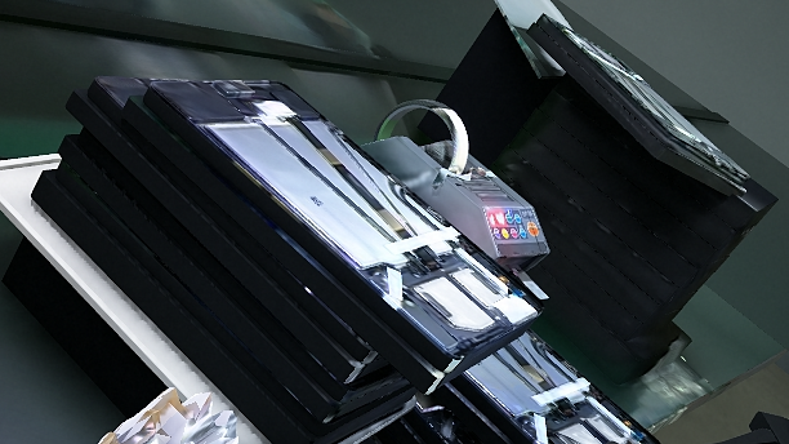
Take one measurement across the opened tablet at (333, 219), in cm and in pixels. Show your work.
Physical span ≈ 24.7 cm
Edges: (172, 81), (490, 354)
Apparent span = √((490 − 172)² + (354 − 81)²) = 419 px
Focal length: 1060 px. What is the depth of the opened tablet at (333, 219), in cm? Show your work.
Distance from the camera = focal length × physical span / apparent span = 1060 × 24.7 / 419 = 62.5 cm
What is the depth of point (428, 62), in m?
1.836
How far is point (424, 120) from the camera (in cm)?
149.4
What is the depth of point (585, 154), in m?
1.157
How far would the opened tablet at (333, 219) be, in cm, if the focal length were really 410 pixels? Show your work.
Distance from the camera = focal length × physical span / apparent span = 410 × 24.7 / 419 = 24.2 cm
